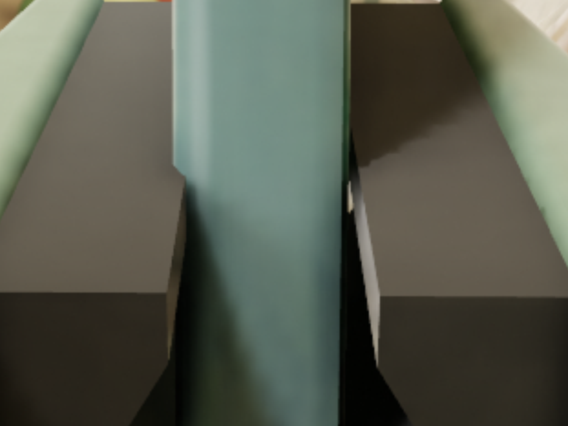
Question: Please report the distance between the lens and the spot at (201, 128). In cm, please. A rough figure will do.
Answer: around 7 centimetres

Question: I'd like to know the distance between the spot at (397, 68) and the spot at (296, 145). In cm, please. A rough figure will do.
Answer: around 2 centimetres

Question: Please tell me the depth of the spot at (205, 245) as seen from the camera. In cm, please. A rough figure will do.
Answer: around 7 centimetres

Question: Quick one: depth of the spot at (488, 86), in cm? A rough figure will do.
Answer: around 8 centimetres

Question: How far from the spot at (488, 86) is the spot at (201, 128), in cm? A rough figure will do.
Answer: around 2 centimetres

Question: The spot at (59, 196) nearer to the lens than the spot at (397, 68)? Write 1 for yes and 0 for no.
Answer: 1

